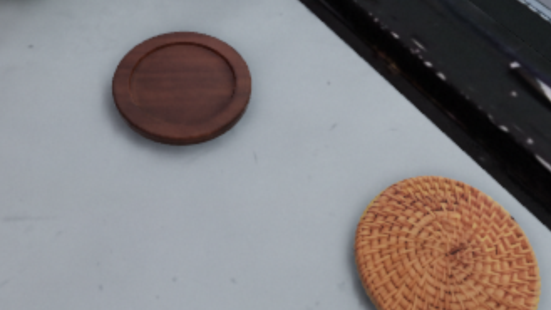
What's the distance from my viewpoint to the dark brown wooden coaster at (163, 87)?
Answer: 317 mm
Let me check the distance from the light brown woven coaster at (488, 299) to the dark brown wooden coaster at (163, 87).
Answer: 225 mm
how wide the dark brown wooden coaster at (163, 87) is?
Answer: 90 mm
